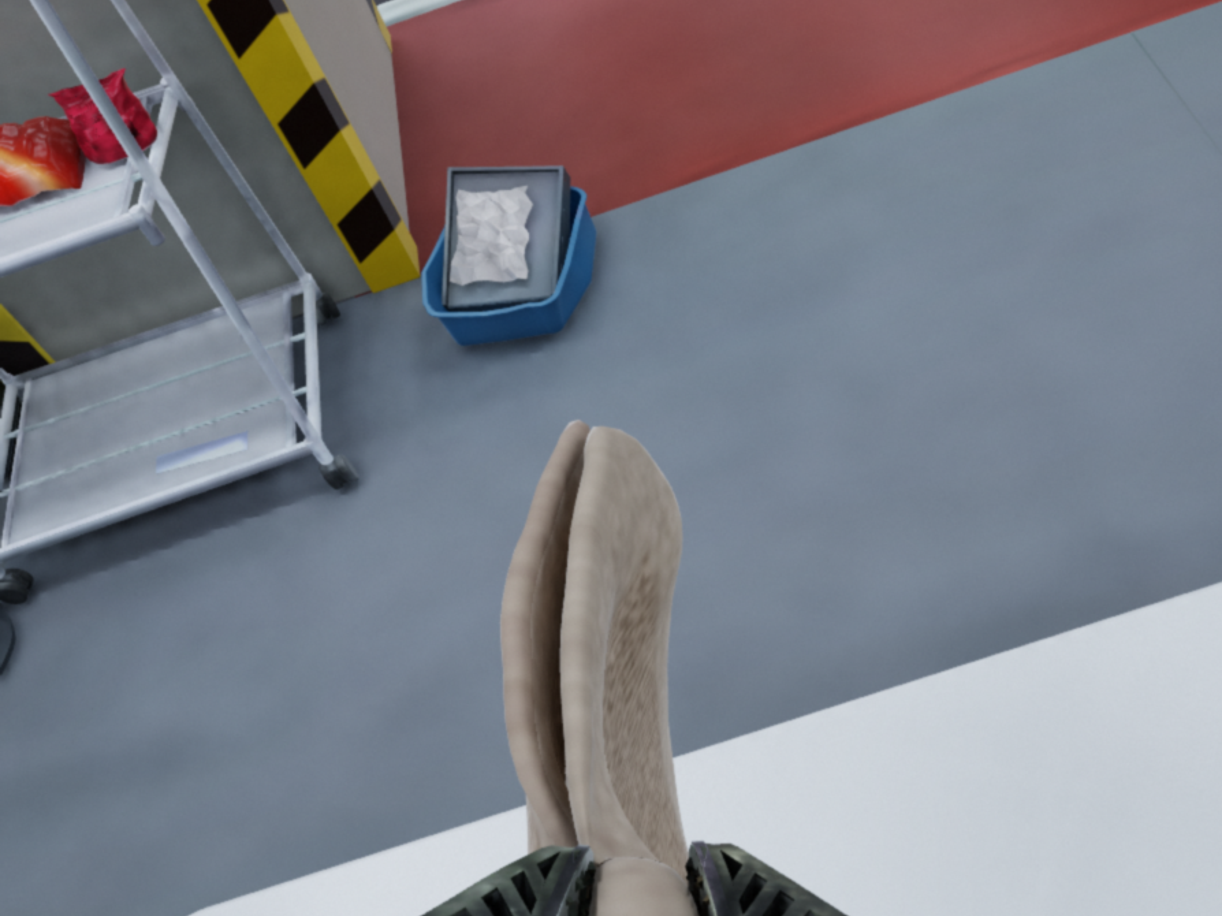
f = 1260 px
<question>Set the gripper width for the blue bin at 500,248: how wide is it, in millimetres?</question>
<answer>I'd put it at 255 millimetres.</answer>
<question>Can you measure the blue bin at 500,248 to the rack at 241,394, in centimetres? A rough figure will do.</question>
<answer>46 centimetres or so.</answer>
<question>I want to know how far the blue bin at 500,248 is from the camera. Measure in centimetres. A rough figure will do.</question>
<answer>I'd estimate 195 centimetres.</answer>
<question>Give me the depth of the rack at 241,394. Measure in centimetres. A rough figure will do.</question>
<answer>Depth: 193 centimetres.</answer>
